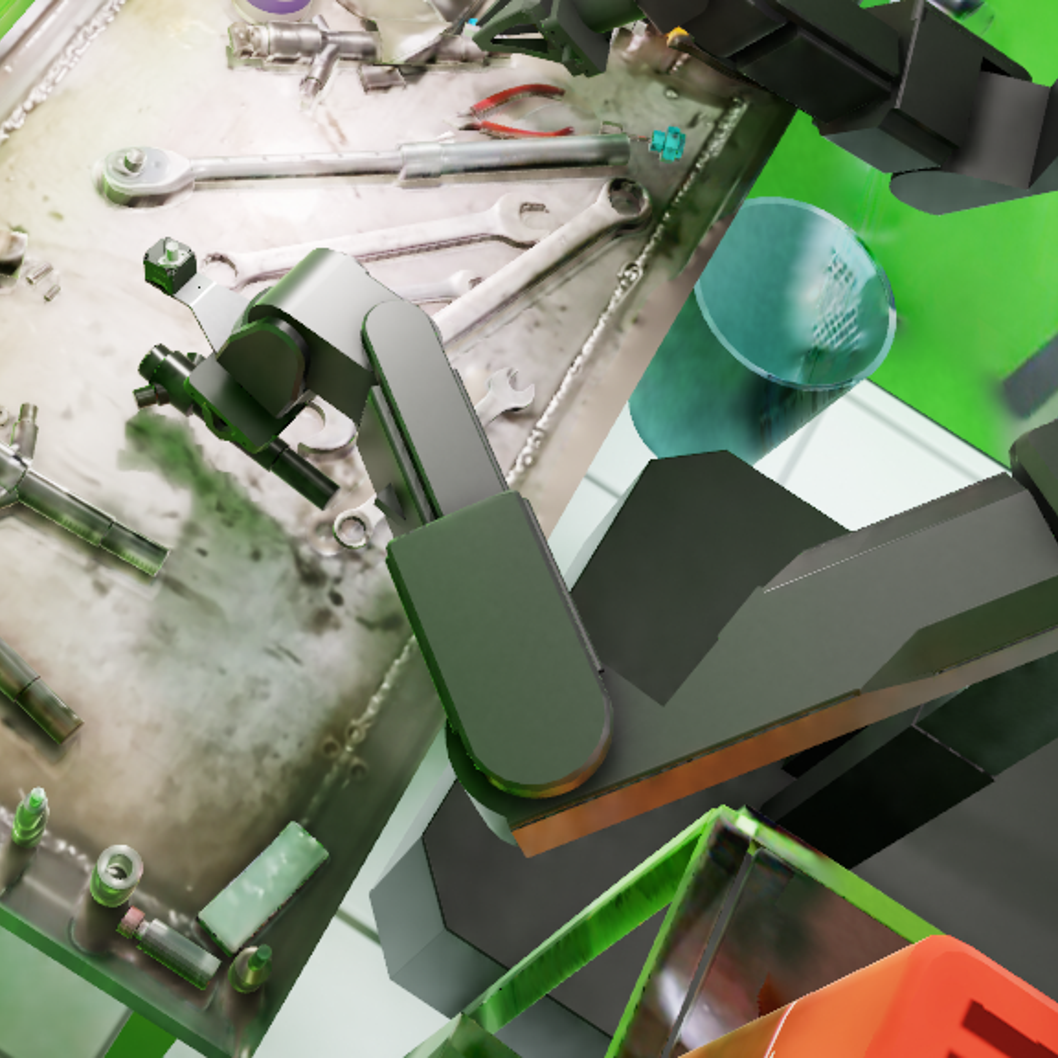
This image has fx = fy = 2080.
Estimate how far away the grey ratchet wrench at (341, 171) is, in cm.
164.0
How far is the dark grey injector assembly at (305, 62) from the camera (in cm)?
166.4
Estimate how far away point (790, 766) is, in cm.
200.5
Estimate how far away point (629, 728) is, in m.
1.096
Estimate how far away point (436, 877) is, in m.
1.887
